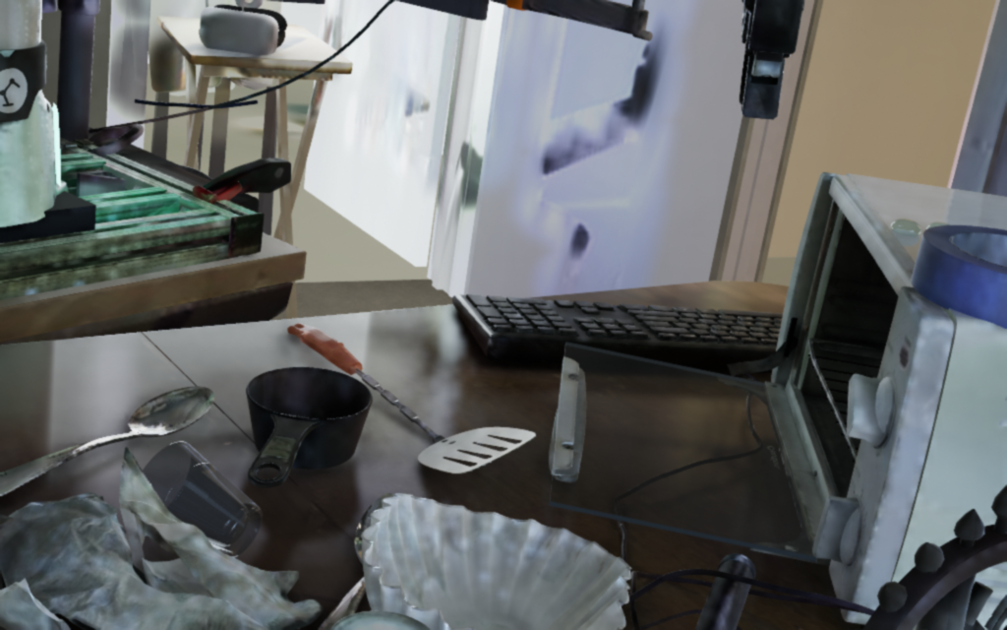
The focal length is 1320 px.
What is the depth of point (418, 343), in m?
1.100
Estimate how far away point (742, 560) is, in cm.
71.0
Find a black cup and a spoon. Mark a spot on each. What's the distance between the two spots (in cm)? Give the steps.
Black cup: at (301, 437), depth ≈ 80.8 cm
Spoon: at (149, 421), depth ≈ 88.3 cm
Difference in the image plane ≈ 11.3 cm
Depth difference = 88.3 - 80.8 = 7.5 cm
Straight-line distance = √(difference in the image plane² + depth difference²) = √(11.3² + 7.5²) = 13.6 cm
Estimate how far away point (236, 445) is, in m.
0.874
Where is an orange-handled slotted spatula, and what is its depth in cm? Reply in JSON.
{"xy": [445, 451], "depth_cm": 88.7}
